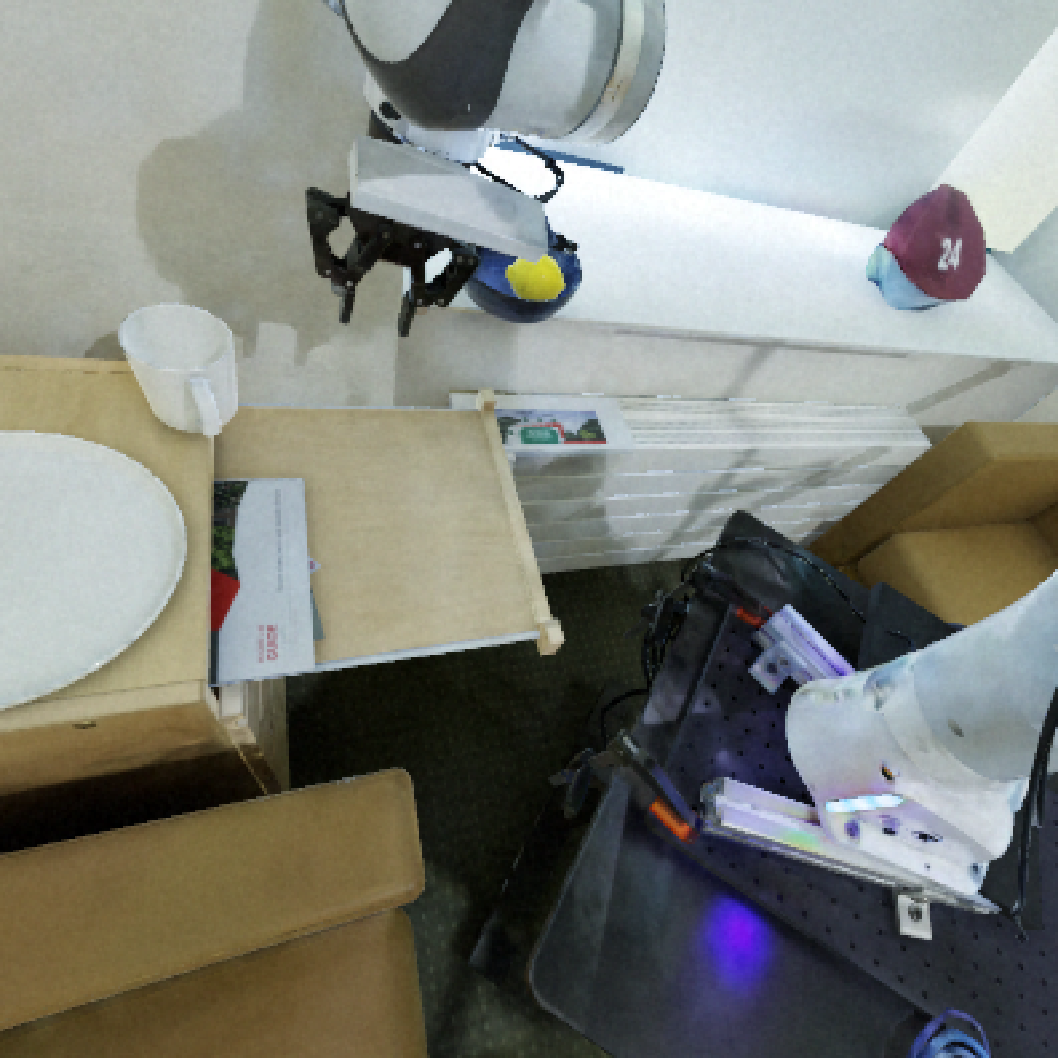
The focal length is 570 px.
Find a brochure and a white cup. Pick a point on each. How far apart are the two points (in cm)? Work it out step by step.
Brochure: at (249, 591), depth ~ 56.3 cm
White cup: at (177, 383), depth ~ 53.0 cm
Gap across the image ~ 20.3 cm
Depth gap = 56.3 - 53.0 = 3.3 cm
Straight-line distance = sqrt(gap across the image**2 + depth gap**2) = sqrt(20.3**2 + 3.3**2) = 20.6 cm
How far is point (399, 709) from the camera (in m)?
1.22
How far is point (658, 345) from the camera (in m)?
0.96
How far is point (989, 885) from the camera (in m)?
0.53
